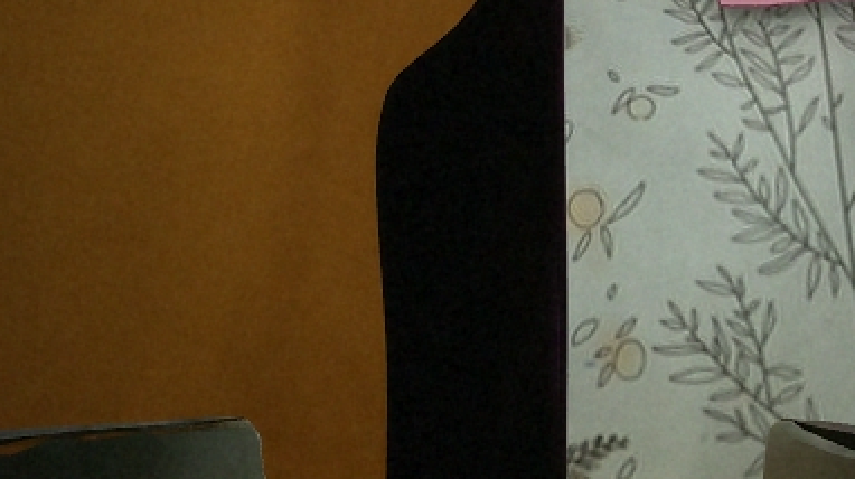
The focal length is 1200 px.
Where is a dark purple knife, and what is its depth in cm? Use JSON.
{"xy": [459, 327], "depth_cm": 10.8}
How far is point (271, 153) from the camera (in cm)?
26.6
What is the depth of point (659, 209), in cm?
26.2
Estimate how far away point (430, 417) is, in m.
0.106
